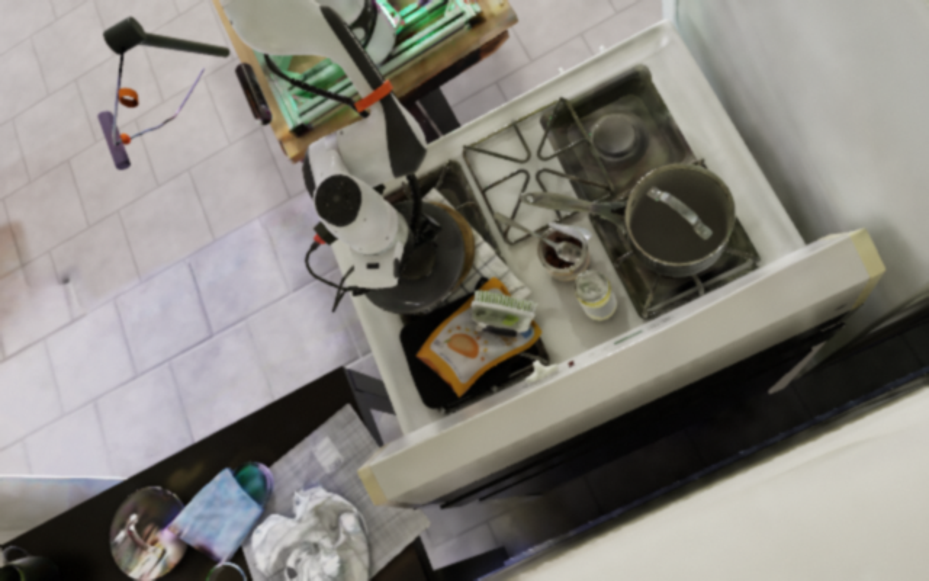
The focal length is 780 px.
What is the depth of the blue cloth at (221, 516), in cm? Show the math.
Physical span ~ 15.4 cm
Edges: (194, 548), (243, 491)
Span in pixels = sqrt((243 - 194)**2 + (548 - 491)**2) = 75 px
Distance = focal length * physical span / span in pixels = 780 * 15.4 / 75 = 160.2 cm
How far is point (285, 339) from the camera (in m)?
2.51
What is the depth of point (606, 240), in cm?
137.3
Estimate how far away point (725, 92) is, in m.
1.42
